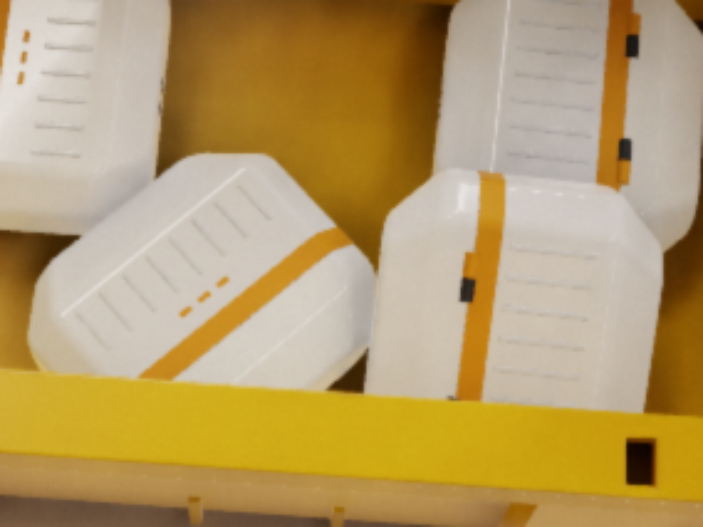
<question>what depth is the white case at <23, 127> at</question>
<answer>Looks like 31.4 cm.</answer>
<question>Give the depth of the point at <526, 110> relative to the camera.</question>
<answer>The point at <526, 110> sits about 31.8 cm away.</answer>
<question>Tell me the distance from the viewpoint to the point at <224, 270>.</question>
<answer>The camera is 30.7 cm from the point at <224, 270>.</answer>
